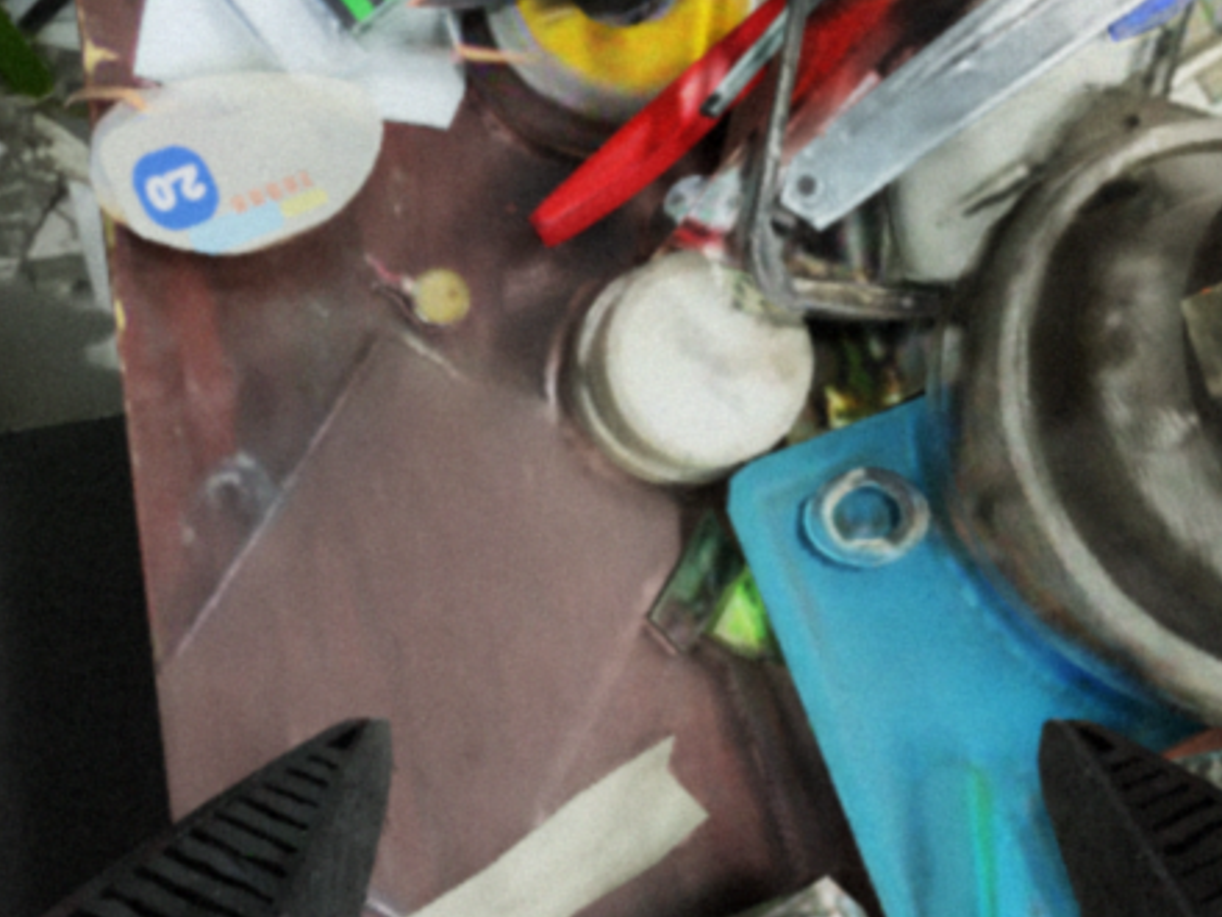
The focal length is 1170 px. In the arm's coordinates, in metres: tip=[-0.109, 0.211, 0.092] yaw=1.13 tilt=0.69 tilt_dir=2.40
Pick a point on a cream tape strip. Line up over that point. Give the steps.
Cream tape strip: pixel (542, 887)
Spot straight below the gripper: (621, 647)
Offset right in the image: about -0.013 m
Offset up in the image: about -0.040 m
Image right, in the arm's axes = (cos(yaw), sin(yaw)) = (cos(1.13), sin(1.13)) = (0.427, 0.904)
Image up, in the arm's axes = (-sin(yaw), cos(yaw)) = (-0.904, 0.427)
Move = offset right * image right + offset up * image up = -0.013 * (0.427, 0.904) + (-0.040) * (-0.904, 0.427) = (0.031, -0.029) m
Target = tip + move = (-0.109, 0.211) + (0.031, -0.029) = (-0.078, 0.182) m
Distance to move = sqrt(0.031^2 + (-0.029)^2) = 0.042 m
Lined up before the move (within 0.02 m)? 0.042 >= 0.02, so no
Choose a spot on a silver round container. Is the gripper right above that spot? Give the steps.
Silver round container: pixel (692, 370)
Spot straight below the gripper: (621, 647)
Offset right in the image: about 0.007 m
Offset up in the image: about 0.048 m
Image right, in the arm's axes = (cos(yaw), sin(yaw)) = (cos(1.13), sin(1.13)) = (0.427, 0.904)
Image up, in the arm's axes = (-sin(yaw), cos(yaw)) = (-0.904, 0.427)
Move = offset right * image right + offset up * image up = 0.007 * (0.427, 0.904) + 0.048 * (-0.904, 0.427) = (-0.040, 0.027) m
Target = tip + move = (-0.109, 0.211) + (-0.040, 0.027) = (-0.149, 0.238) m
Distance to move = sqrt((-0.040)^2 + 0.027^2) = 0.048 m
Lined up (within 0.02 m)? 0.048 >= 0.02, so no
